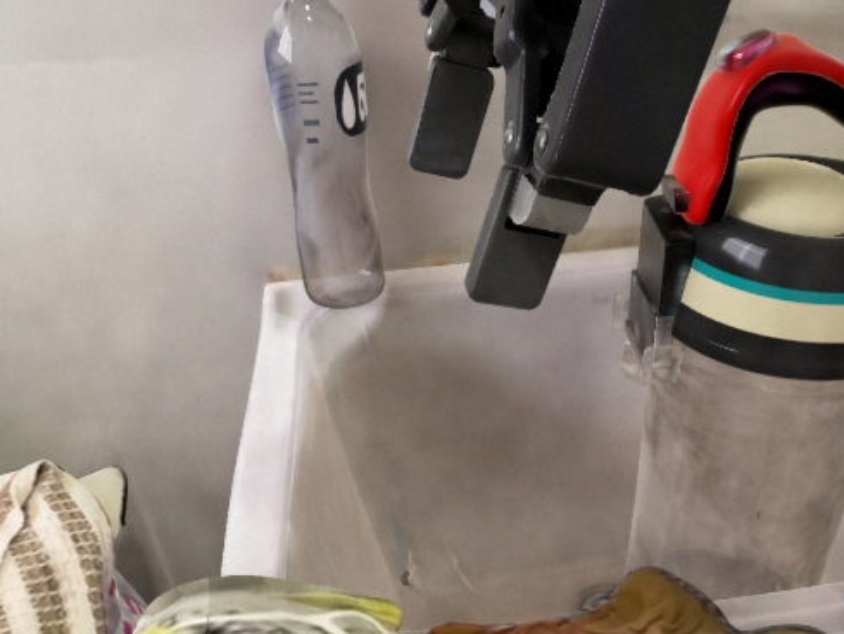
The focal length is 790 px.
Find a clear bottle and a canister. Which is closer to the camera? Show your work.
Clear bottle: at (320, 140), depth: about 48.2 cm
Canister: at (815, 330), depth: about 39.6 cm
Compare the depths: 39.6 < 48.2
Closer to the camera: canister
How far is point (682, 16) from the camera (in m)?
0.153
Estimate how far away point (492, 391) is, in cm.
63.3
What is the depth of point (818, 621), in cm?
39.0
